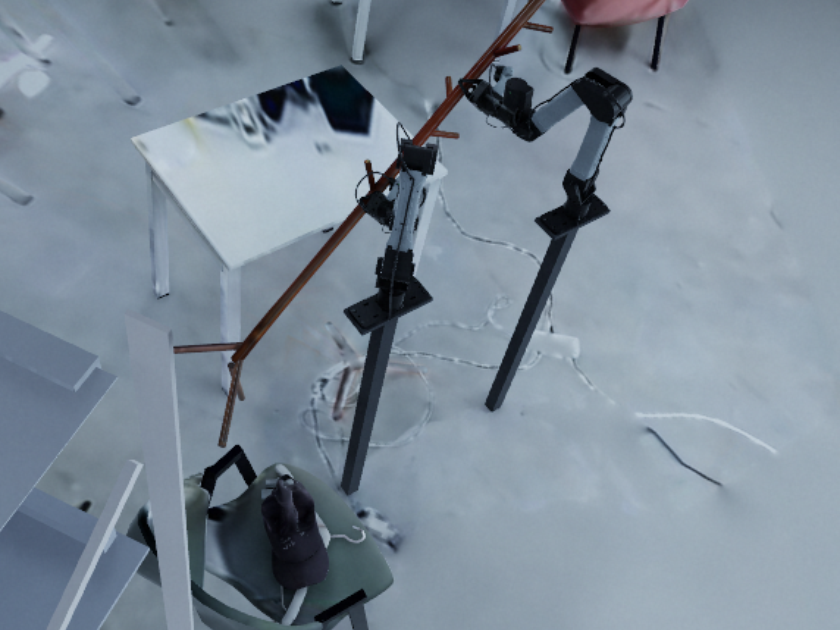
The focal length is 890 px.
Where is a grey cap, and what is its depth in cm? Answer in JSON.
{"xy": [291, 573], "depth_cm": 220.5}
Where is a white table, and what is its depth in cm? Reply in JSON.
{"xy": [315, 159], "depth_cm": 280.5}
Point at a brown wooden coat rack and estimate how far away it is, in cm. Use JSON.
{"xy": [285, 301], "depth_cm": 255.3}
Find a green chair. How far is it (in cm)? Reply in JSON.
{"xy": [216, 532], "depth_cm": 230.9}
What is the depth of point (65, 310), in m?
3.23
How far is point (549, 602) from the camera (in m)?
2.74
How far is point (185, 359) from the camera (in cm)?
315.3
